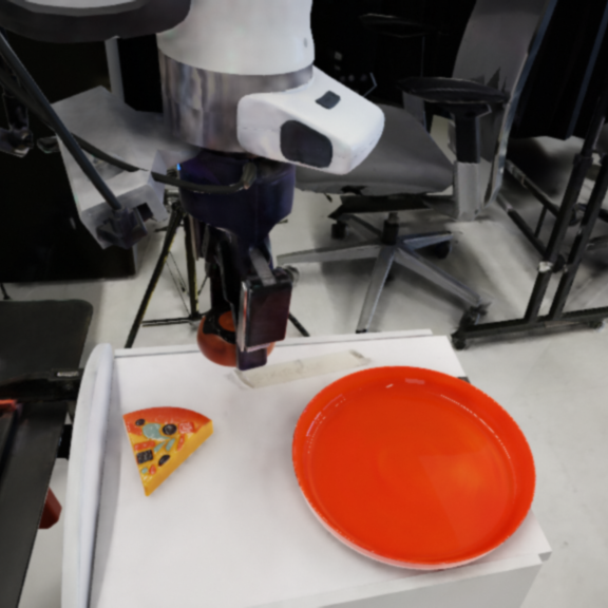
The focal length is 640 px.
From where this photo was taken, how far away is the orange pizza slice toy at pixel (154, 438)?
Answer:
Looks like 460mm.
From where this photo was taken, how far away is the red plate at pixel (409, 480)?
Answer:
Looks like 477mm.
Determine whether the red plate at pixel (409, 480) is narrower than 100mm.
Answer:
No
